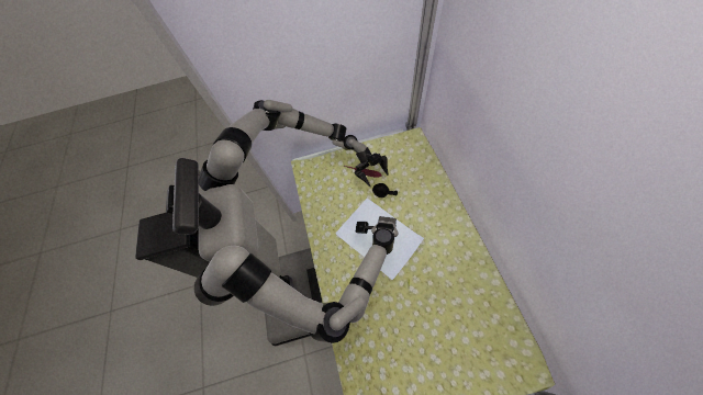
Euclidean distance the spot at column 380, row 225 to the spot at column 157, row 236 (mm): 604
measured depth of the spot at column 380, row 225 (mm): 889
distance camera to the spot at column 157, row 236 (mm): 699
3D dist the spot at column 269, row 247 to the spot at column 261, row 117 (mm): 436
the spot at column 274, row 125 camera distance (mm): 951
